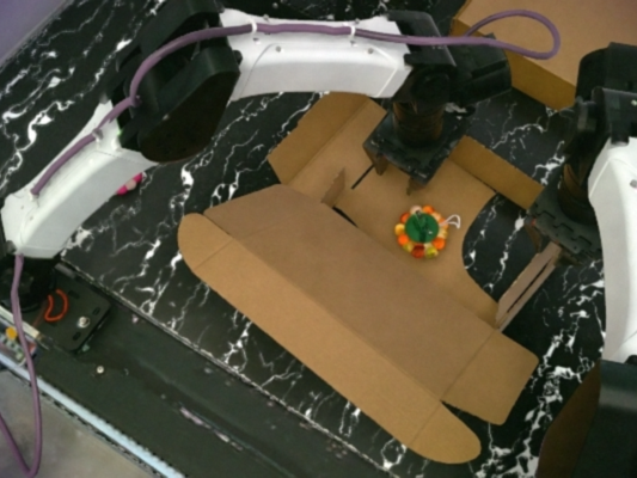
- At what distance from the camera does the open brown cardboard box at [253, 253] appear?
- Somewhere near 72 centimeters.
- How far is the point at [257, 391] from where the picture was taken?
- It's 85 centimeters away.
- What distance is the point at [436, 356] from the camera at?
- It's about 72 centimeters away.
- What's the z-distance of the point at [132, 184] from the camera?
- 94 centimeters.
- In this photo, does the point at [491, 233] lie less than 60 centimeters from the point the shot was taken from?
- No
